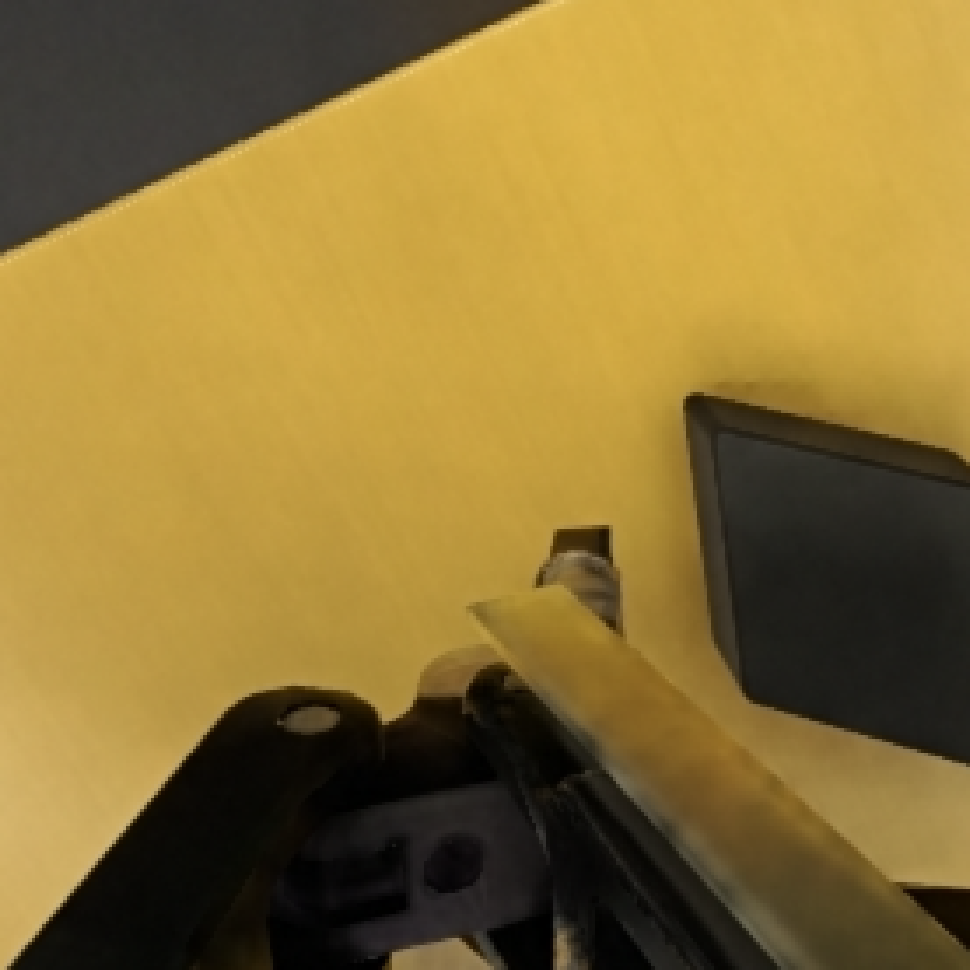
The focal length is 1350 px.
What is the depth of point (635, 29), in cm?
19.9
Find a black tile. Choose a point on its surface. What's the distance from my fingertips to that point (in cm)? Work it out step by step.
Where the fingertips would meet: at (841, 588), depth: about 17.1 cm
Black tile: at (898, 576), depth: about 20.5 cm
Ahead = object depth - fingertip depth = 20.5 - 17.1 = 3.4 cm
Right of the fingertips: about 1.4 cm
Down from the fingertips: about 0.3 cm
Straight-line distance = sqrt(ahead^2 + right^2 + down^2) = sqrt(3.4^2 + 1.4^2 + 0.3^2) = 3.7 cm
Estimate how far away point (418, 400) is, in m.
0.21
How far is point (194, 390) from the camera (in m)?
0.21
